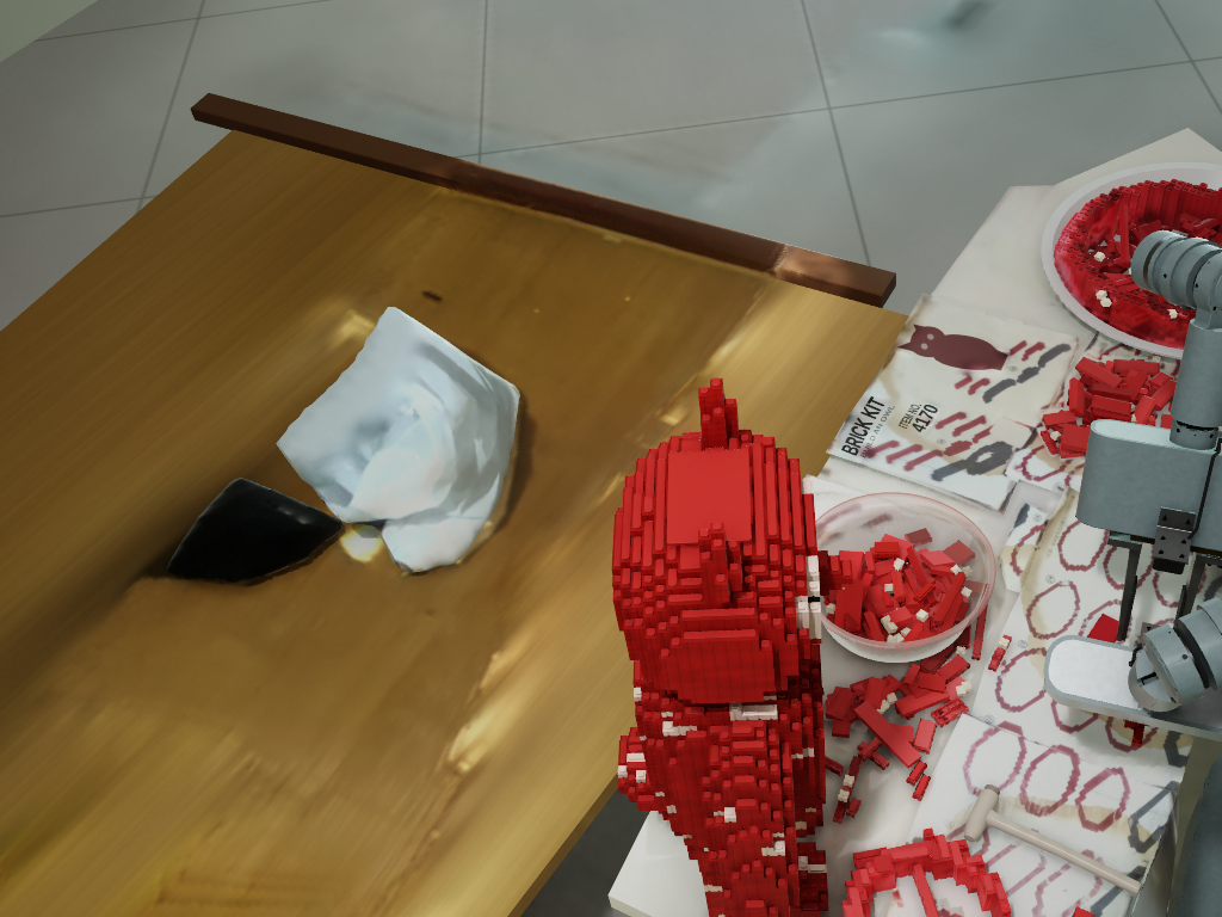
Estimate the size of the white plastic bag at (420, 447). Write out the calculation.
True span: about 28.7 cm
Opposite edges: (337, 378), (494, 508)
Apparent span = sqrt((494 - 337)^2 + (508 - 378)^2) = 204 px
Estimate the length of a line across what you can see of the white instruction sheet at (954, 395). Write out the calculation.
True span: about 19.1 cm
Opposite edges: (884, 363), (1033, 431)
Apparent span = sqrt((1033 - 884)^2 + (431 - 363)^2) = 164 px
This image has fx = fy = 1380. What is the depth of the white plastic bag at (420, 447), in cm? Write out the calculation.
Distance from the camera = focal length * true span / apparent span = 1380 * 28.7 / 204 = 194.1 cm
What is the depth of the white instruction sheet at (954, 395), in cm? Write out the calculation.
Distance from the camera = focal length * true span / apparent span = 1380 * 19.1 / 164 = 160.7 cm
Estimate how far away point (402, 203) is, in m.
2.50
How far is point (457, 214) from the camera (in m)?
2.46
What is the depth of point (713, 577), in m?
0.83
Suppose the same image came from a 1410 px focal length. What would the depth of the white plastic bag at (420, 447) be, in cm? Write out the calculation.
Distance from the camera = focal length * true span / apparent span = 1410 * 28.7 / 204 = 198.4 cm
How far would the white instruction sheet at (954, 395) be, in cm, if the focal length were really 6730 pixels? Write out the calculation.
Distance from the camera = focal length * true span / apparent span = 6730 * 19.1 / 164 = 783.8 cm
